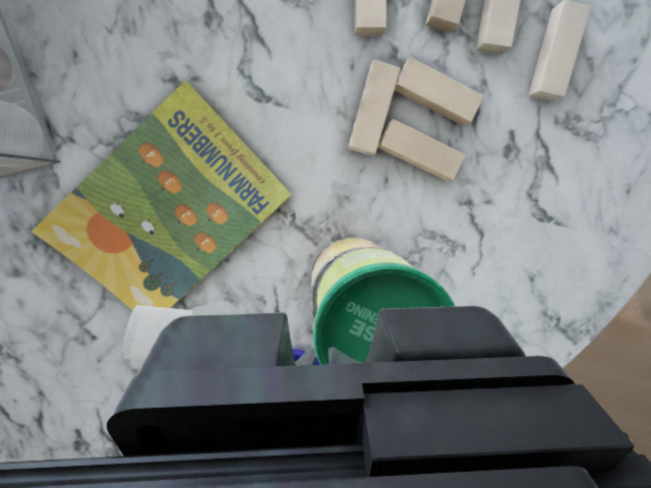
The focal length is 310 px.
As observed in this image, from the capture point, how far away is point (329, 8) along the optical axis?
27.0cm

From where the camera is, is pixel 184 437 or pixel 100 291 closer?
pixel 184 437

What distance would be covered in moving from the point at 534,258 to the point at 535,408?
0.334m

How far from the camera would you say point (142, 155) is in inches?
10.58

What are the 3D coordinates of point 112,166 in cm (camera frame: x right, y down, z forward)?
(-18.5, -6.8, 26.7)

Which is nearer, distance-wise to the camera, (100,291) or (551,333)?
(100,291)

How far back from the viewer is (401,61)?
27.9 centimetres

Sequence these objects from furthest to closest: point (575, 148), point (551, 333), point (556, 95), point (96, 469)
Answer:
point (551, 333)
point (575, 148)
point (556, 95)
point (96, 469)

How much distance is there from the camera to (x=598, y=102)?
292mm

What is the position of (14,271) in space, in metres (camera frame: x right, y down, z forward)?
(-0.298, 0.027, 0.295)

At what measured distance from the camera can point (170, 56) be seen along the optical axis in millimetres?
271

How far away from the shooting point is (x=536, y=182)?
301mm

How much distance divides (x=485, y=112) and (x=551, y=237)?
14.3cm

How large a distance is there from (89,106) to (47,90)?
0.036 m

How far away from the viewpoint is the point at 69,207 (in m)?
0.270

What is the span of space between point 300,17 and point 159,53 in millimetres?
128

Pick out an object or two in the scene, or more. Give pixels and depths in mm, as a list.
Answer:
- wooden block (415,85): 268 mm
- picture book (154,205): 280 mm
- tub (351,244): 266 mm

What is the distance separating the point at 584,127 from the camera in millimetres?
295
